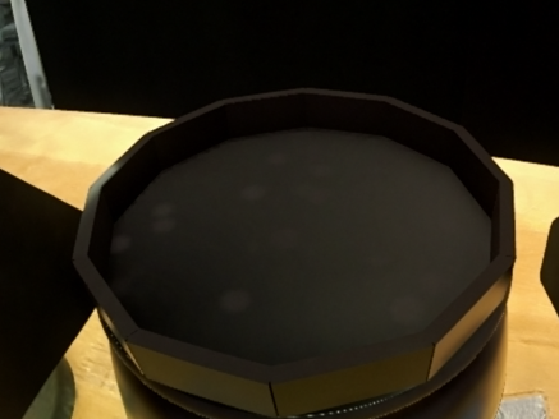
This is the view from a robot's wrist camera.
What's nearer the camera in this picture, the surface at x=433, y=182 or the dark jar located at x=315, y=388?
the dark jar located at x=315, y=388

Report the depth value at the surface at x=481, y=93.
573 mm

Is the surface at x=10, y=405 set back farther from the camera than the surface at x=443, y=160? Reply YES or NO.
NO

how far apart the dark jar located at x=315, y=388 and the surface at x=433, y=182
44 mm

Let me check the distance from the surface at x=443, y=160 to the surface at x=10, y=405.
75 mm

